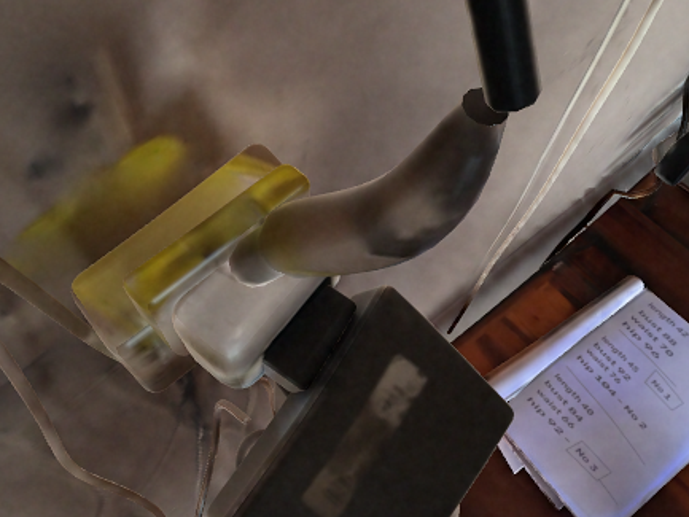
how far apart point (320, 317) and point (603, 231)
Use centimeters. A rough figure will do. Answer in a sentence.
I'd say 60 cm.
Depth to point (632, 215), please. Use centimeters. A rough figure will do. Answer in a sentence.
Point (632, 215) sits about 70 cm away.
Depth of the dark power cord at (603, 199) from the viewer, in centimeters? A rough figure will do. Answer in a sentence.
Its depth is about 72 cm.
I'm checking: the white open notebook at (595, 400) further than 30 cm from the camera? Write 1 for yes and 0 for no.
1
Give me the depth of point (320, 317). Use centimeters. A rough figure will do. Tell me briefly.
Somewhere near 16 cm.
Which of point (436, 458) and point (619, 245) is the camera farther from? Tell me briefly.
Point (619, 245).
Distance, point (436, 458) to the dark power cord at (603, 199), in centimeters? A rough figure will do. Tell me briefly.
Approximately 63 cm.
